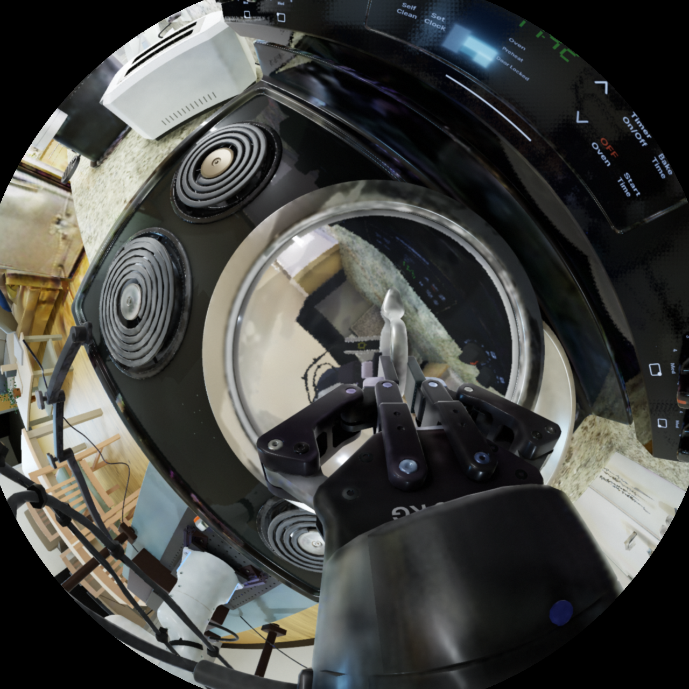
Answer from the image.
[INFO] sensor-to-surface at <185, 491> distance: 30 cm
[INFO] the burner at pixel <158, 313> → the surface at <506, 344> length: 40 cm
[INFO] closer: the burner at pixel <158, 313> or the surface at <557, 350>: the surface at <557, 350>
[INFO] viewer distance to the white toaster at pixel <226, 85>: 26 cm
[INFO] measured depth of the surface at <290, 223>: 19 cm
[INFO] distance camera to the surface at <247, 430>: 20 cm
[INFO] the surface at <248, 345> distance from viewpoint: 20 cm
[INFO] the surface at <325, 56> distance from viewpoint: 14 cm
